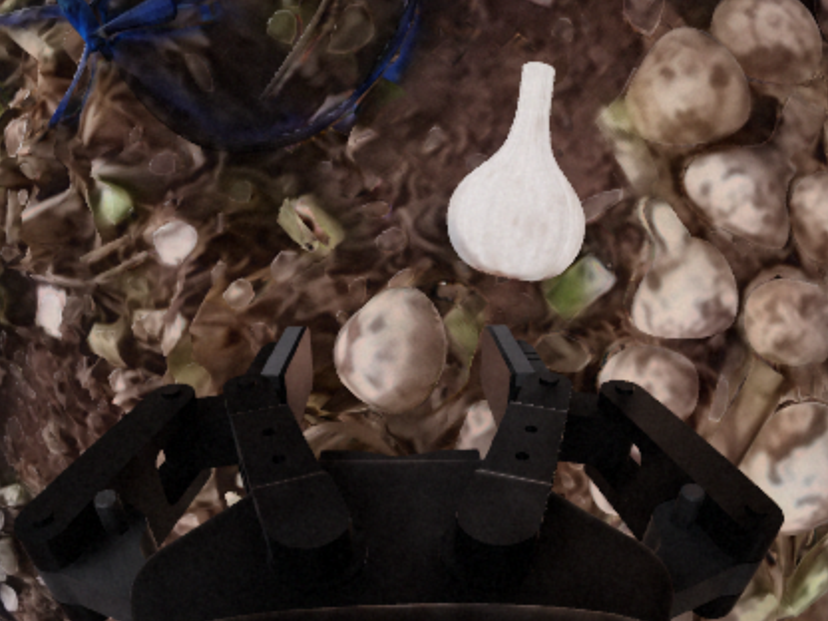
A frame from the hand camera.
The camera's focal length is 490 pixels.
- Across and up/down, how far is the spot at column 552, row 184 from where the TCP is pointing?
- right by 4.9 centimeters / up by 5.6 centimeters
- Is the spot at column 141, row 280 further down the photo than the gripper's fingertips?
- no
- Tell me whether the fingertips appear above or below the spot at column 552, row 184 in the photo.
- below
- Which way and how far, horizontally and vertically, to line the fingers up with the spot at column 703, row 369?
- right by 12.8 centimeters / down by 1.5 centimeters
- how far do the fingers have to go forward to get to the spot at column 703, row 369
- approximately 1.2 centimeters
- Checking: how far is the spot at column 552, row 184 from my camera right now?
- approximately 14.5 centimeters
